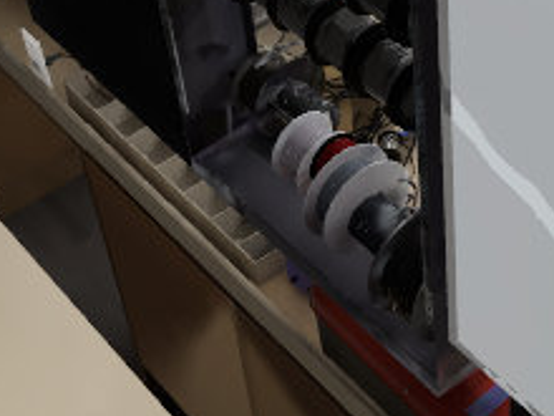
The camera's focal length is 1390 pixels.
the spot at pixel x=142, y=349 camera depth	3.5 meters
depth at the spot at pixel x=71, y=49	2.8 meters
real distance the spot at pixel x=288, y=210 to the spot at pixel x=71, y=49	0.6 meters
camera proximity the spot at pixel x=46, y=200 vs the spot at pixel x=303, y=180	the spot at pixel x=303, y=180
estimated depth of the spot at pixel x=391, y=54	1.9 meters
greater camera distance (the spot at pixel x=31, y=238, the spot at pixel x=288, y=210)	the spot at pixel x=31, y=238
